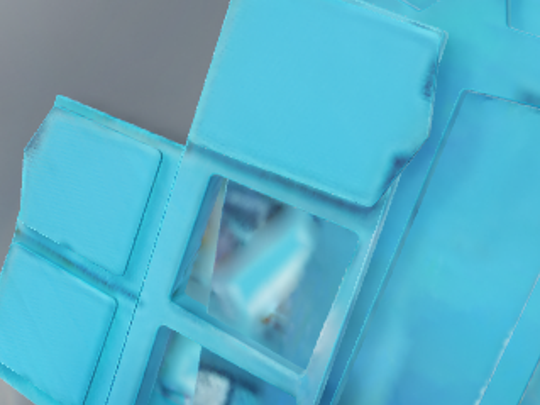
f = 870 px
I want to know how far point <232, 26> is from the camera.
about 20.1 cm

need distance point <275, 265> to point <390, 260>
about 2.7 cm

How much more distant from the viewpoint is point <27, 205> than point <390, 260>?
about 3.5 cm

